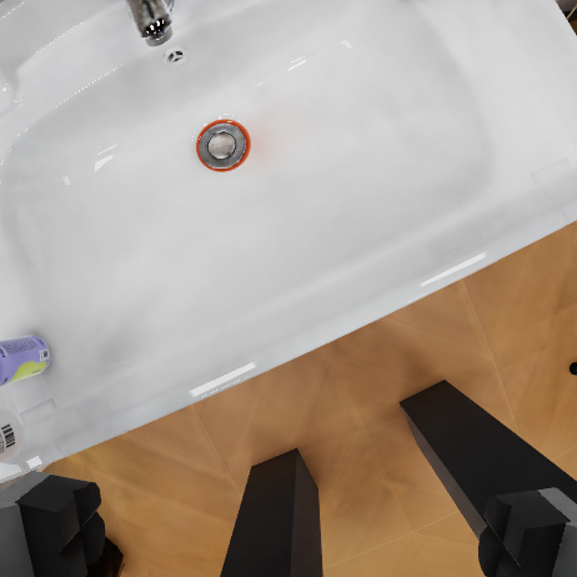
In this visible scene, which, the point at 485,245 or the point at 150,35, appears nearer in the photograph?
the point at 150,35

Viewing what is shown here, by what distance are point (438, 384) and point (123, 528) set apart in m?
1.041

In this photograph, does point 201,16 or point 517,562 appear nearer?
point 517,562

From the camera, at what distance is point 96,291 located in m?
0.511

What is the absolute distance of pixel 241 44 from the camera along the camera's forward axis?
48.9cm

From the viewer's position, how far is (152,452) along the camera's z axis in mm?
1221

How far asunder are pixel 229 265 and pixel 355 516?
1.004m

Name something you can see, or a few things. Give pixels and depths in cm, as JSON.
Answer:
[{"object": "purple bottle", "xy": [10, 359], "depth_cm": 37.3}]

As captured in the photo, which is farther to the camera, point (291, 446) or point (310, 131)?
point (291, 446)

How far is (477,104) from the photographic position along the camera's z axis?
16.82 inches

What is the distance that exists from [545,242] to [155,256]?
3.554 ft

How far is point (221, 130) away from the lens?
0.563 m

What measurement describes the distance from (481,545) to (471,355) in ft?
3.934

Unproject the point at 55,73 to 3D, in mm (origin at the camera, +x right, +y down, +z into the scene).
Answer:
(-266, -246, 442)

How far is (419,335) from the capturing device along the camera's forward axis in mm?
1183

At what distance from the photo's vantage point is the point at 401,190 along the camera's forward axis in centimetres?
48.6

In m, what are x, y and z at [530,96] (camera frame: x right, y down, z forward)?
(0.257, -0.208, 0.419)

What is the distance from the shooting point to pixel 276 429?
120.5 cm
